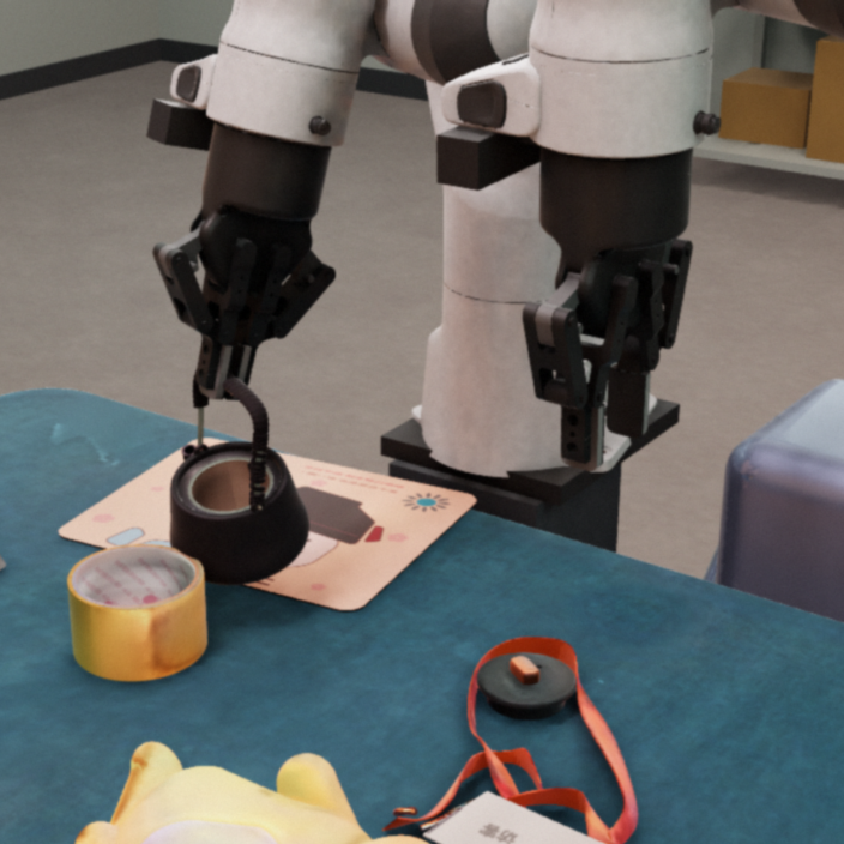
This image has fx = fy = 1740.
To fit around the black teapot lid, the fingers should spread 60mm.
From the lens, the black teapot located at <260, 542> is about 1147mm away.
